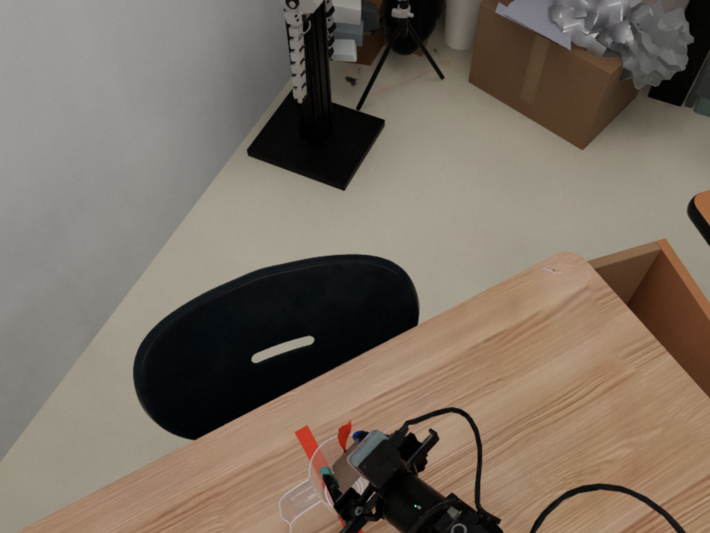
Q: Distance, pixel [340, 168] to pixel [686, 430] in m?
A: 1.38 meters
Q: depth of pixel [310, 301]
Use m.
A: 1.09 meters
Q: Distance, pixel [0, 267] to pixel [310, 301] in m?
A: 0.76 meters
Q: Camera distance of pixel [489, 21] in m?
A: 2.13 meters
